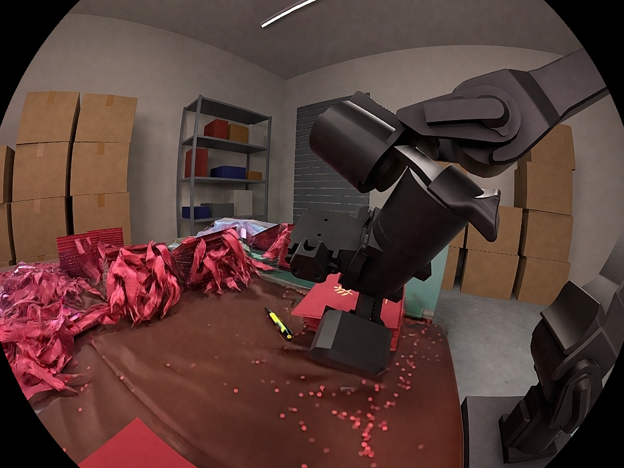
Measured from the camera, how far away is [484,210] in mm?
103

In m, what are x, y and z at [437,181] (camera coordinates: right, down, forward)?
(0.072, -0.030, 0.115)

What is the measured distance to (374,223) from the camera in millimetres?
168

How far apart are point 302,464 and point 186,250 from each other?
0.465 meters

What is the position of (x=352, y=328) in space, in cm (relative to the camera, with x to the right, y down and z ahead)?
(3.1, 7.2, 16.0)

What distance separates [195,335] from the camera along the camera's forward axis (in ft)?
0.975

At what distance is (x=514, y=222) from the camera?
4.434 ft

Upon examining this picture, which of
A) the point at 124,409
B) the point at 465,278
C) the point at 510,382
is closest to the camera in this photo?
the point at 124,409

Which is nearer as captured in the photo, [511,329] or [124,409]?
[124,409]

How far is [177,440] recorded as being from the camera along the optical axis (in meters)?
0.117

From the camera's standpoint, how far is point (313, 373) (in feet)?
0.787

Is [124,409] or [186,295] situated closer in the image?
[124,409]

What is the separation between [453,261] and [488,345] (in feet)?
3.087

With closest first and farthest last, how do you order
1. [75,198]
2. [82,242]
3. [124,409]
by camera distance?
[124,409]
[82,242]
[75,198]

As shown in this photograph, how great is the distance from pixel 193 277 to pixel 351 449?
1.456 ft

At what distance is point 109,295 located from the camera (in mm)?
276

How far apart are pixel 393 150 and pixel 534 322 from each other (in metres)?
1.900

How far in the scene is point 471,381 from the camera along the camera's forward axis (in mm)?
684

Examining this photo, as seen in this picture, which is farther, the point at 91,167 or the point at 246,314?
the point at 91,167

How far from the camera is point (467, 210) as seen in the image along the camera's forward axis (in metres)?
0.109

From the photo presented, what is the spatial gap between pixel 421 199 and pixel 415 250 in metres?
0.037

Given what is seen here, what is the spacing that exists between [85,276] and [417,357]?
0.792 m

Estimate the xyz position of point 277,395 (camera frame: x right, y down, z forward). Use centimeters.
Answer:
(-3.8, 17.6, 20.3)
